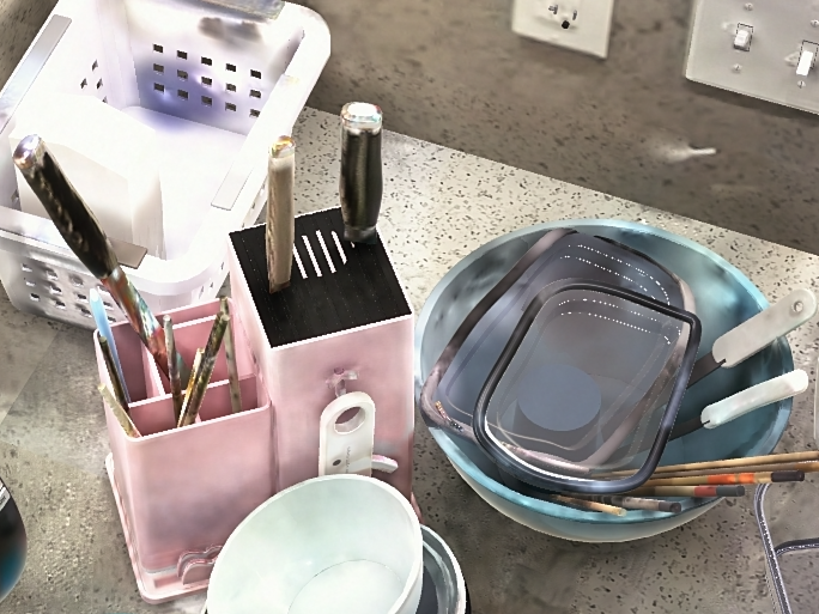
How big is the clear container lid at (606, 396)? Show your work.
True span ≈ 12.9 cm
Opposite edges: (498, 357), (674, 421)
Span in the image = √((674 - 498)² + (421 - 357)²) = 187 px
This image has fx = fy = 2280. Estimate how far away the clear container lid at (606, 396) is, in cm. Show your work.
Distance = focal length · true span / span in the image = 2280 · 12.9 / 187 = 157.3 cm
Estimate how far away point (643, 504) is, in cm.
148.5
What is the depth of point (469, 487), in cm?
164.0
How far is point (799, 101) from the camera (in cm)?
163.4
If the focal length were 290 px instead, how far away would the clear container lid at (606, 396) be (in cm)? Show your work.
Distance = focal length · true span / span in the image = 290 · 12.9 / 187 = 20.0 cm
